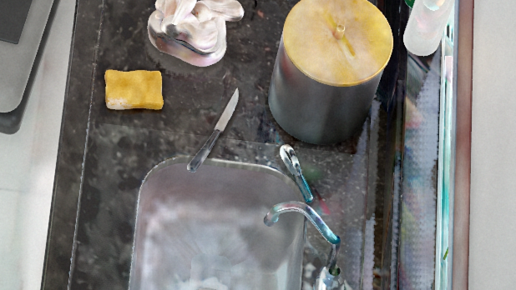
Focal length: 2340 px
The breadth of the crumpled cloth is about 14 centimeters.
